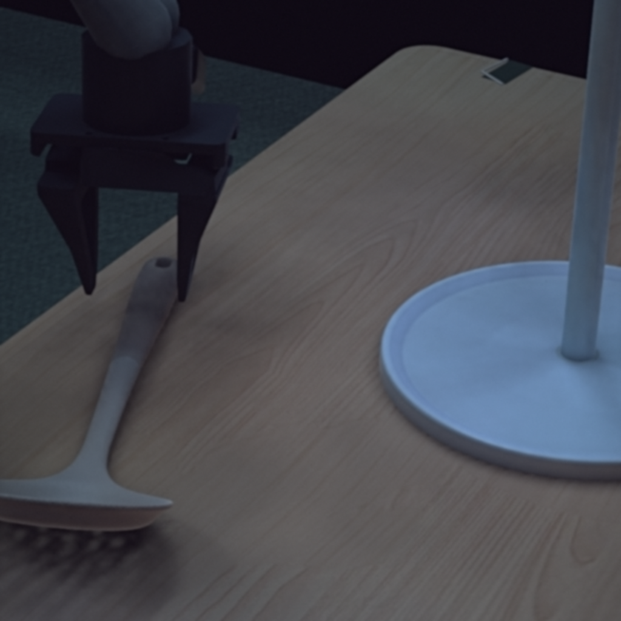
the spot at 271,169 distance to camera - 54.3 in
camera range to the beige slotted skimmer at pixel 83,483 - 41.7 in
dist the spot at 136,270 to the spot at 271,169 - 6.2 in
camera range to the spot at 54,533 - 40.7 in
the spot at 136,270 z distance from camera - 49.6 in
